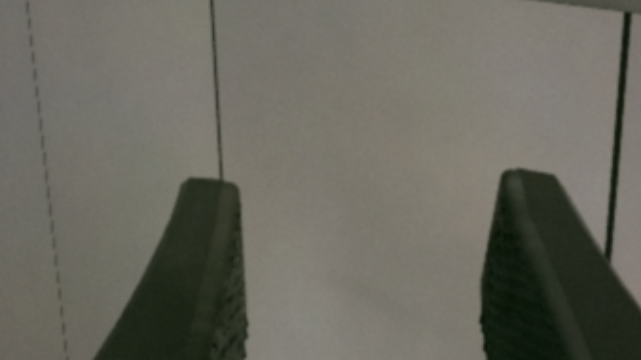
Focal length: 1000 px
* **point 473,296 distance from lens:** 0.598 metres
* **point 10,129 depth estimate:** 1.211 metres
* **camera range to point 425,192:** 0.616 metres
* **farther target (point 73,154, point 329,270):** Point 73,154
* **farther object (point 42,290 | point 103,150):** Point 42,290
